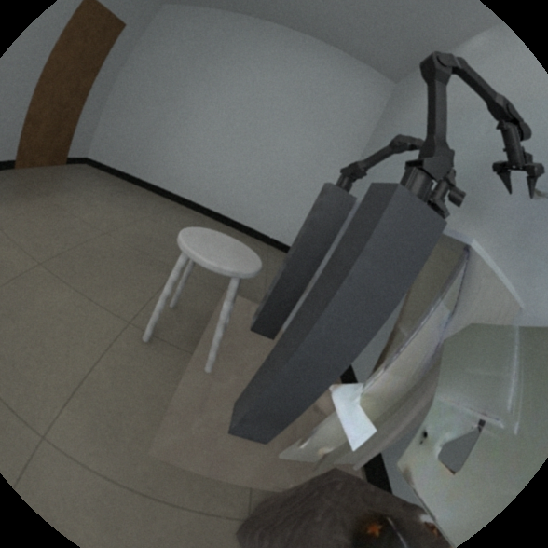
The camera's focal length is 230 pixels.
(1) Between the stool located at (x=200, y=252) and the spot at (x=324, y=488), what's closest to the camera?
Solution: the spot at (x=324, y=488)
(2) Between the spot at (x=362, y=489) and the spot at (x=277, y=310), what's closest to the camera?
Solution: the spot at (x=362, y=489)
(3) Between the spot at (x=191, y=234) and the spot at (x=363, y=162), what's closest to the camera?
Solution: the spot at (x=191, y=234)
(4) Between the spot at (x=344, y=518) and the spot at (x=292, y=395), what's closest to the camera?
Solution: the spot at (x=344, y=518)
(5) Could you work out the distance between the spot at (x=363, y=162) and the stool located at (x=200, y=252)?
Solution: 784 millimeters
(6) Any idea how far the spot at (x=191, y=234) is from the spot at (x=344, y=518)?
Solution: 867 millimeters
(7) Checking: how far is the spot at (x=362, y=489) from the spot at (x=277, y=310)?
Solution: 924 millimeters
